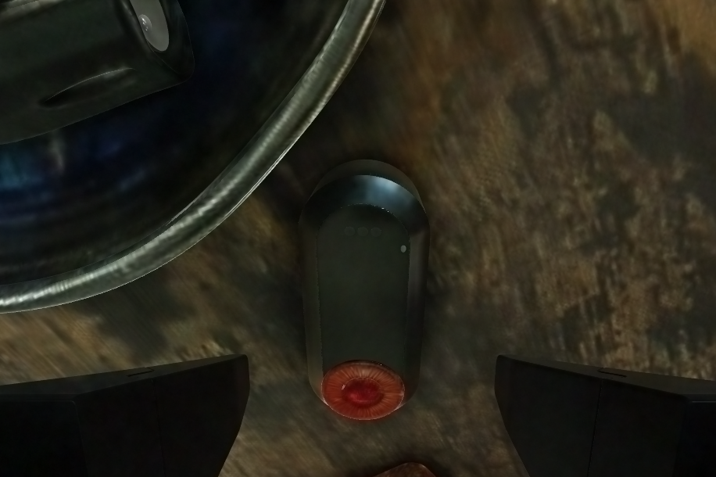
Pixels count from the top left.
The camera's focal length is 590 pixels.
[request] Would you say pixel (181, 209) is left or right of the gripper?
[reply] Left
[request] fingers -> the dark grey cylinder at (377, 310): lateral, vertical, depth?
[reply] Right by 0 centimetres, up by 0 centimetres, forward by 4 centimetres
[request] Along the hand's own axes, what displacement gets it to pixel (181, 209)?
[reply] Left by 5 centimetres, up by 4 centimetres, forward by 1 centimetre
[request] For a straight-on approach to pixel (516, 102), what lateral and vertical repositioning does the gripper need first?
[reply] Right by 4 centimetres, up by 6 centimetres
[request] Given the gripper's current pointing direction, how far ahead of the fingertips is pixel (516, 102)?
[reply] About 4 centimetres
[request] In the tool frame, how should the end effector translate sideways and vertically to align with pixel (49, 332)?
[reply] Left by 12 centimetres, down by 2 centimetres
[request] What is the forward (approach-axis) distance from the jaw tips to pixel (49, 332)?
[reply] About 8 centimetres
